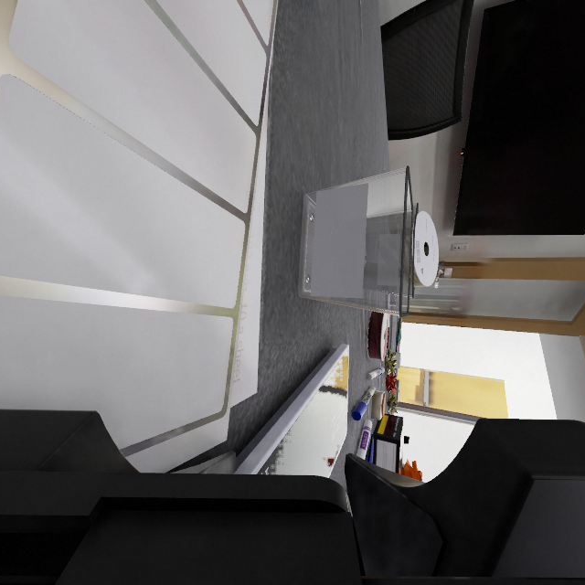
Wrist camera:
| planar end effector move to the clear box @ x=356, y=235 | 4.4 centimetres right / 9.8 centimetres up |
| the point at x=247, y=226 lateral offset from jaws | 2.4 centimetres left |
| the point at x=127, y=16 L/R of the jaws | Left |
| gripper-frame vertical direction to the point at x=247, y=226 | Up |
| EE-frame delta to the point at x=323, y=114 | 2.7 centimetres right / 19.2 centimetres up / 19.6 centimetres forward |
